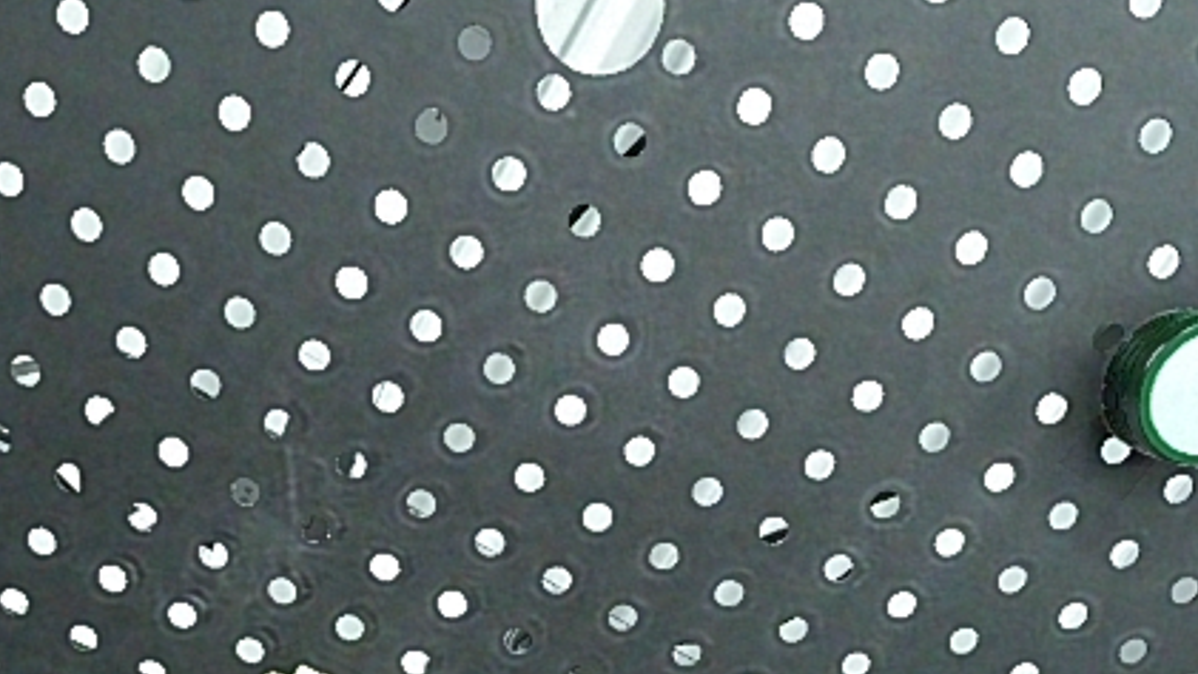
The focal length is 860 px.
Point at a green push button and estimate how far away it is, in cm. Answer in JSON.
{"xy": [1182, 379], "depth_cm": 15.3}
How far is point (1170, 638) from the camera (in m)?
0.181
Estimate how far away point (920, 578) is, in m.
0.177
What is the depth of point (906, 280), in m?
0.161
